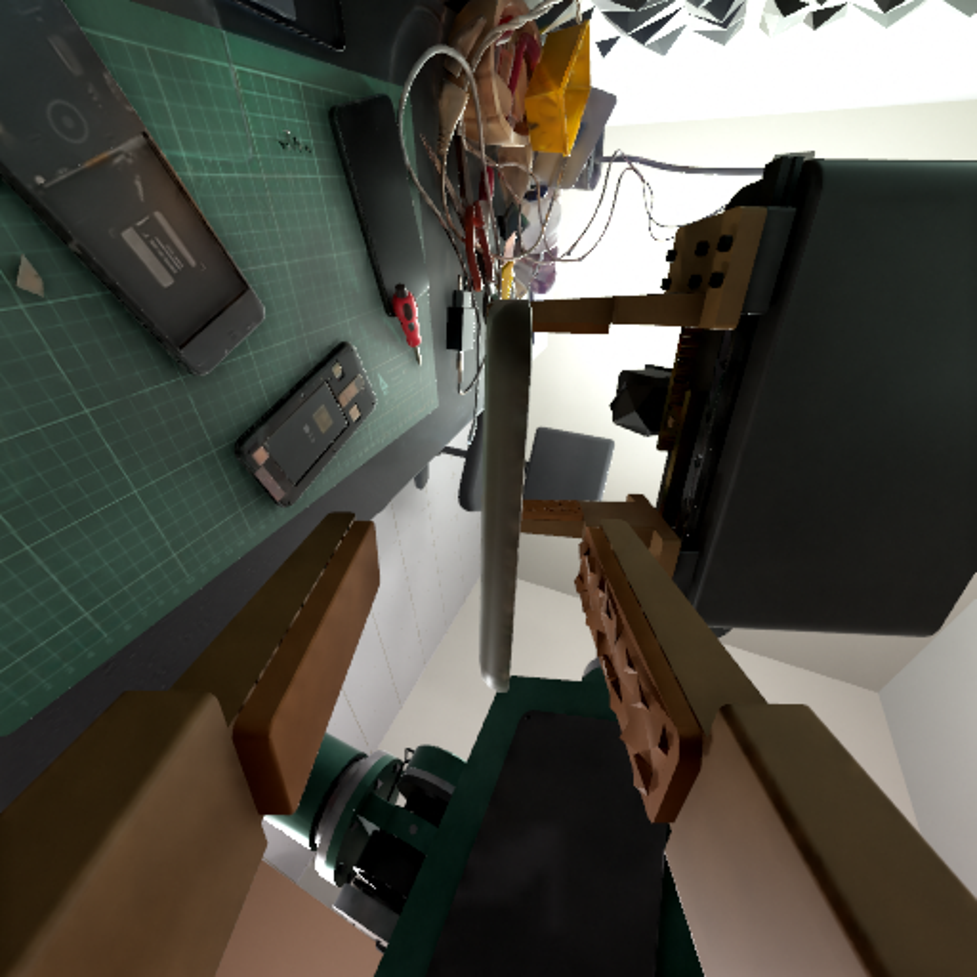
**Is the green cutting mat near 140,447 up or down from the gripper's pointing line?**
down

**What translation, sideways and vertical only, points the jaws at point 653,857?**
11.5 cm right, 30.9 cm down

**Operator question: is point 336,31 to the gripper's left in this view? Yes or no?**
yes

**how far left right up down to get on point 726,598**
8.2 cm right, 5.5 cm down

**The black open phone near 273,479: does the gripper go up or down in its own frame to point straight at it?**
down

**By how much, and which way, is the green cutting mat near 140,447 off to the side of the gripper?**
19.6 cm left

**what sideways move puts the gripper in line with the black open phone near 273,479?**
16.1 cm left

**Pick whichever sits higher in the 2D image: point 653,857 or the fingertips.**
the fingertips

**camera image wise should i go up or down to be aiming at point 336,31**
up

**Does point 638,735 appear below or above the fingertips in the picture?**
below

